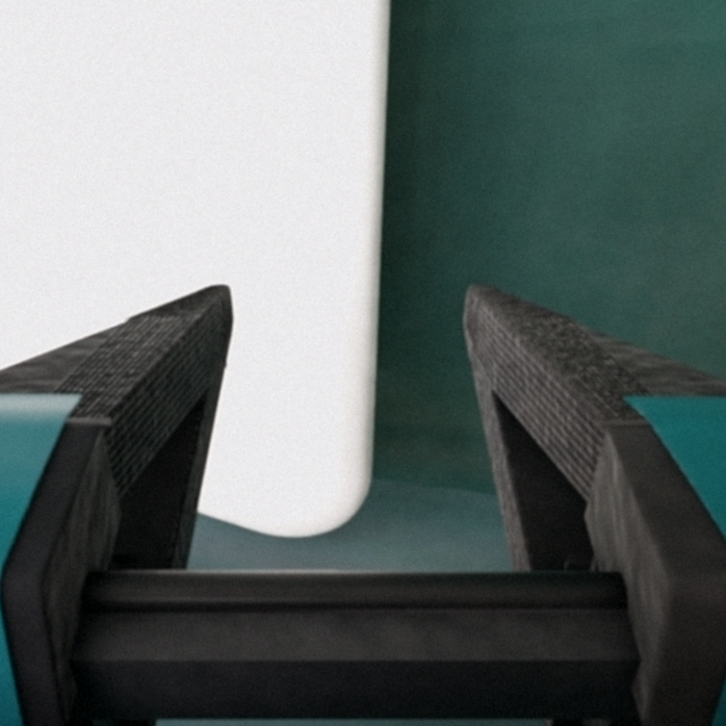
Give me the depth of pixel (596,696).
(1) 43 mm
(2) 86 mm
(2)

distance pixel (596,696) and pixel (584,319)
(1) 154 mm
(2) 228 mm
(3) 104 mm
(1)

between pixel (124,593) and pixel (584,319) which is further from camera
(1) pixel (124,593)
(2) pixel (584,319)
(2)

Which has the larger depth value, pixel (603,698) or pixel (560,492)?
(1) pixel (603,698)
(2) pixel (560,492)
(2)

